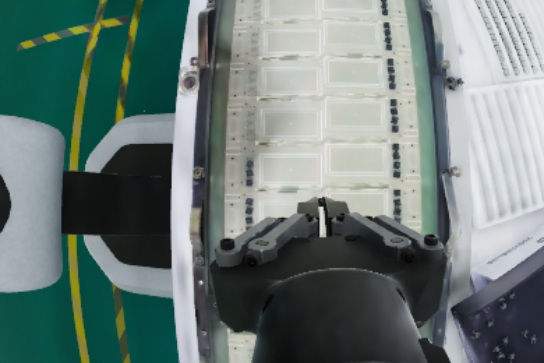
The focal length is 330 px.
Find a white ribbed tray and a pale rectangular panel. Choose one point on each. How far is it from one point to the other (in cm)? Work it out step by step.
White ribbed tray: pixel (534, 46), depth ≈ 36.2 cm
Pale rectangular panel: pixel (318, 168), depth ≈ 30.5 cm
Gap in the image plane ≈ 35.9 cm
Depth gap = 36.2 - 30.5 = 5.7 cm
Straight-line distance = √(gap in the image plane² + depth gap²) = √(35.9² + 5.7²) = 36.3 cm
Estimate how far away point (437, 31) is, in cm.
29.4
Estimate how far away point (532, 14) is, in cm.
37.1
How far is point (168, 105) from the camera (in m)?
1.071
